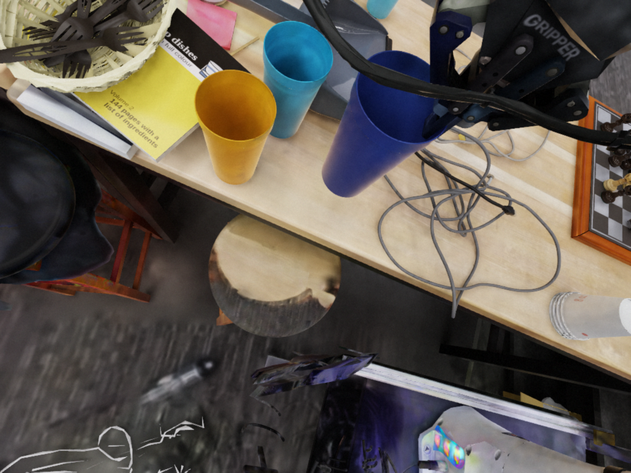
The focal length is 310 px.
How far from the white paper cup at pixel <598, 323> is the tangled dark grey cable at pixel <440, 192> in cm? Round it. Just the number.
34

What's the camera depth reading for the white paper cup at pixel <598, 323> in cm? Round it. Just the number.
50

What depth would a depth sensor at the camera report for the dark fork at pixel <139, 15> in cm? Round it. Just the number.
39

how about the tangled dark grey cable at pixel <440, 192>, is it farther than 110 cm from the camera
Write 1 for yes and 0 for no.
0

